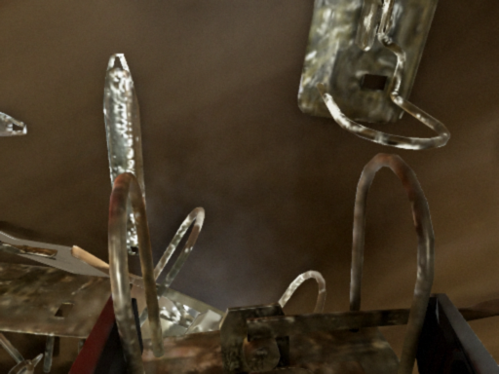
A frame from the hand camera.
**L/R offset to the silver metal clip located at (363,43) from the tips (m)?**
0.042 m right

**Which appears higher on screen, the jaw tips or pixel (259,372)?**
The jaw tips

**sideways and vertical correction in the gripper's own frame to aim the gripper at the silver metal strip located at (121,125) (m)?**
0.074 m left; 0.021 m up

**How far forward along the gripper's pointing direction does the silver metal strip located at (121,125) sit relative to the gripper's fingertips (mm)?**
About 121 mm

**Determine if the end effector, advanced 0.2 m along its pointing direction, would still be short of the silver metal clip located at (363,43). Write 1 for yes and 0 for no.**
0

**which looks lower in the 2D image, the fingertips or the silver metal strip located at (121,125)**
The fingertips

